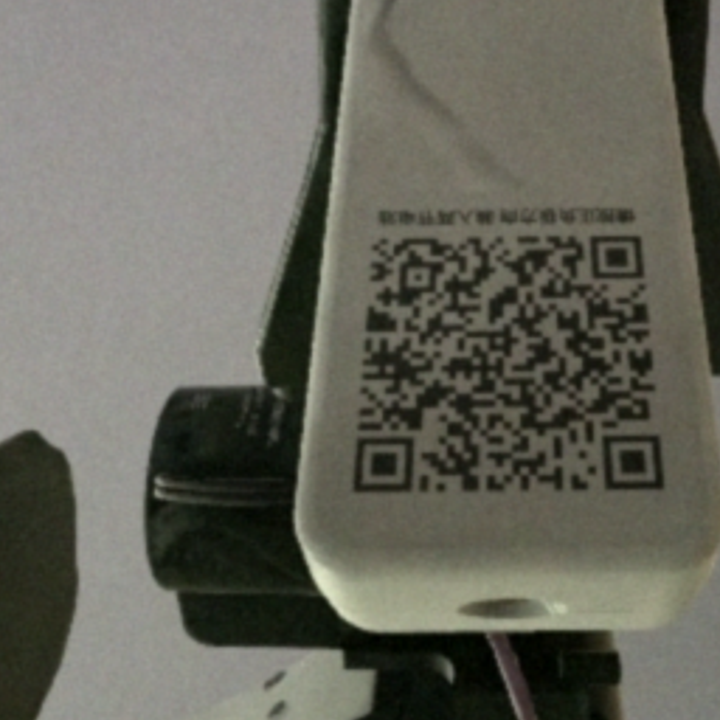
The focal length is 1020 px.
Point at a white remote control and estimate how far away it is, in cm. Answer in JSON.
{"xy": [510, 426], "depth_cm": 8.5}
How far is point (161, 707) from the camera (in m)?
0.733
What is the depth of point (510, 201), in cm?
9.8
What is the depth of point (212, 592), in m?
0.269
